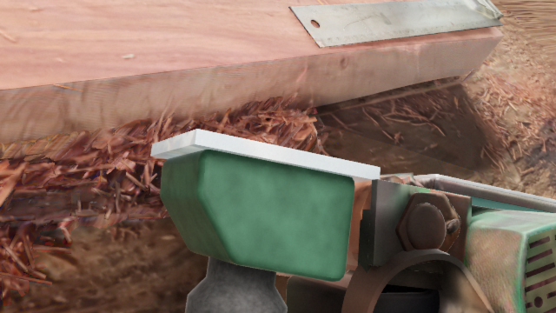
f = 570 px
### Is the surface at [438, 49] in front of the surface at [230, 219], as seen from the camera?
Options: Yes | No
No

### Check whether the distance from the camera to the surface at [545, 252] exceeds 10 cm.
Options: No | Yes
Yes

### how far away is the surface at [231, 143] from the camera in this shot
Options: 88.0 cm | 59.1 cm | 39.7 cm | 26.6 cm
26.6 cm

### Please estimate how far the surface at [231, 143] lies from the surface at [438, 49].
Options: 136.3 cm | 39.5 cm | 73.4 cm | 21.3 cm
39.5 cm

### Is the separation between the surface at [241, 295] and the camera under 50 cm?
Options: No | Yes
Yes

### Tell me the distance from the camera to the surface at [360, 255].
Options: 44.0 cm | 65.9 cm | 29.3 cm | 98.9 cm
29.3 cm

### At what distance from the camera does the surface at [24, 70] appear?
Options: 60.9 cm | 13.0 cm | 6.0 cm | 28.1 cm
28.1 cm

### Please determine how far apart the surface at [24, 70] and the surface at [241, 295] are.
Options: 15.5 cm | 9.0 cm
15.5 cm

